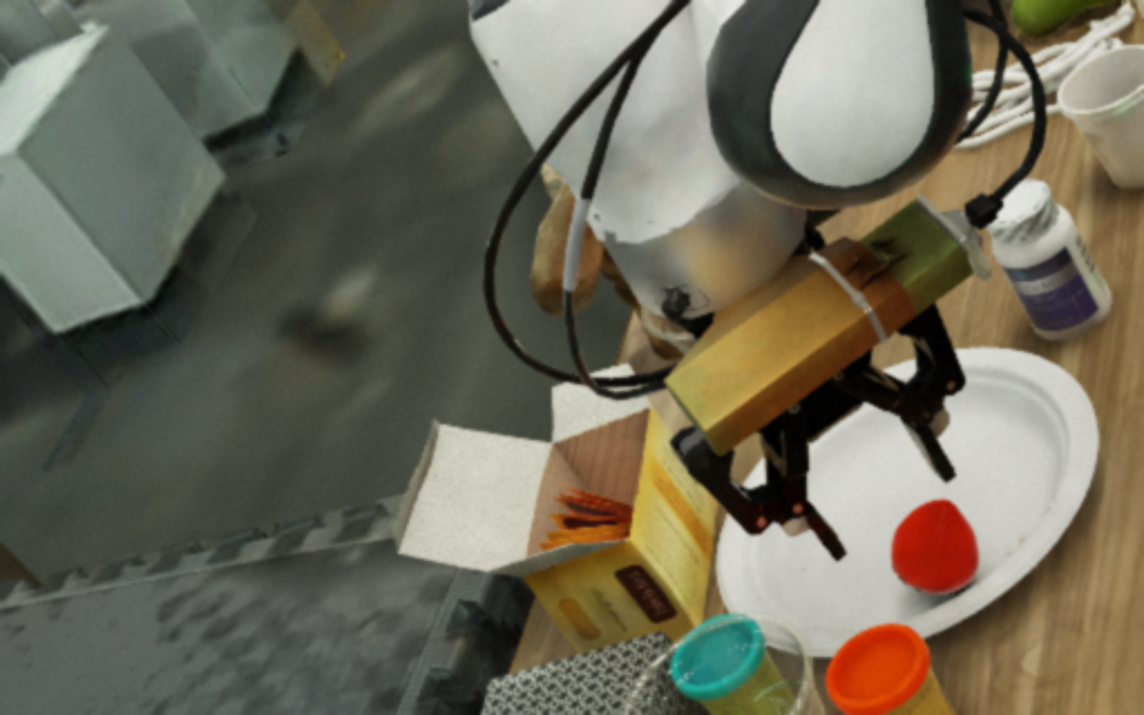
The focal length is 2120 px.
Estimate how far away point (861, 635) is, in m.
1.001
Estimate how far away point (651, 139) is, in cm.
87.0
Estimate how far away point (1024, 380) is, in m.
1.136
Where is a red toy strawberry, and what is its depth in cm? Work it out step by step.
Pixel: (937, 532)
Edges: (935, 500), (935, 593)
Span in the image = 593 - 500 = 93 px
Real span ~ 4.6 cm
Distance = focal length * real span / span in the image = 2120 * 4.6 / 93 = 104.9 cm
